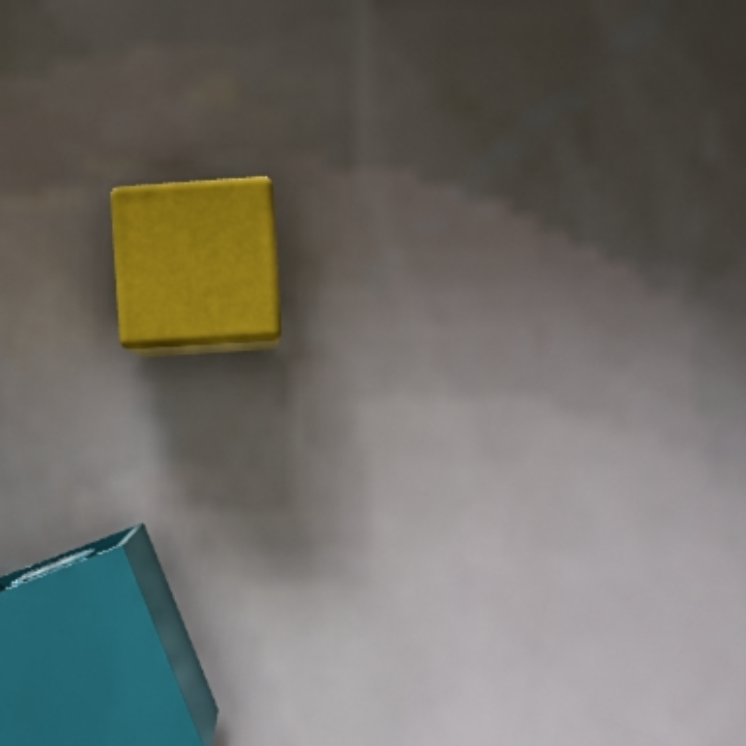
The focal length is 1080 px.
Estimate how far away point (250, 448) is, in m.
0.205
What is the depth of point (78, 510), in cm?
20.7
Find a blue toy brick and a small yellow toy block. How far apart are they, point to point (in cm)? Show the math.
Blue toy brick: at (39, 650), depth ≈ 17.8 cm
Small yellow toy block: at (186, 247), depth ≈ 17.9 cm
Gap in the image plane ≈ 7.1 cm
Depth gap = 17.9 - 17.8 = 0.1 cm
Straight-line distance = √(gap in the image plane² + depth gap²) = √(7.1² + 0.1²) = 7.1 cm
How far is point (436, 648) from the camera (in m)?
0.205
